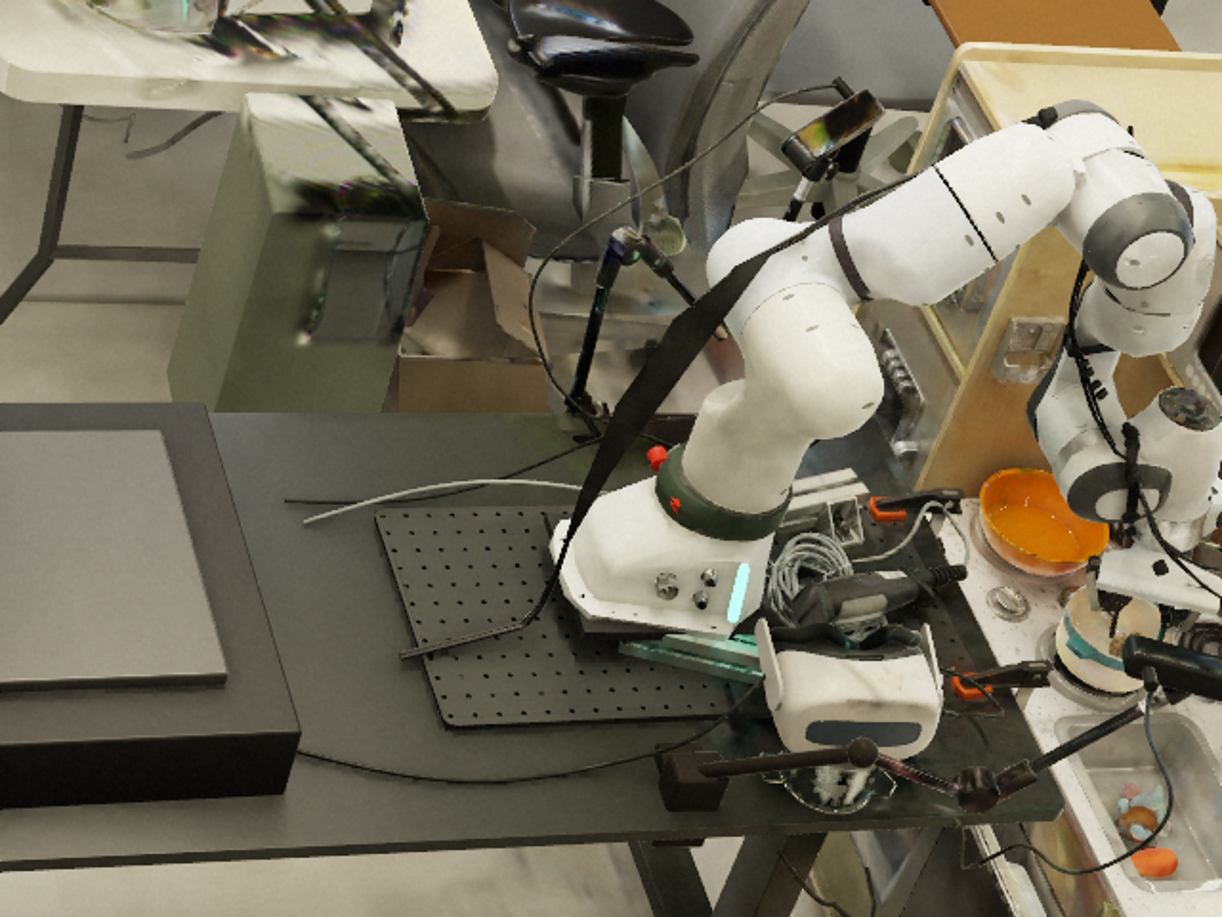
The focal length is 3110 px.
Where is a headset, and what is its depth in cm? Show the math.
Pixel: (904, 696)
Endpoints: (764, 687), (942, 693)
Apparent span = √((942 − 764)² + (693 − 687)²) = 178 px
True span ≈ 17.5 cm
Depth = focal length × true span ÷ apparent span = 3110 × 17.5 ÷ 178 = 305.8 cm
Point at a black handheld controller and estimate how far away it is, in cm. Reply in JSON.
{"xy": [879, 591], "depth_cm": 321.8}
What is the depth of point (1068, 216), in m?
2.954
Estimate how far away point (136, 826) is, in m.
2.806
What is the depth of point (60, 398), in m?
4.268
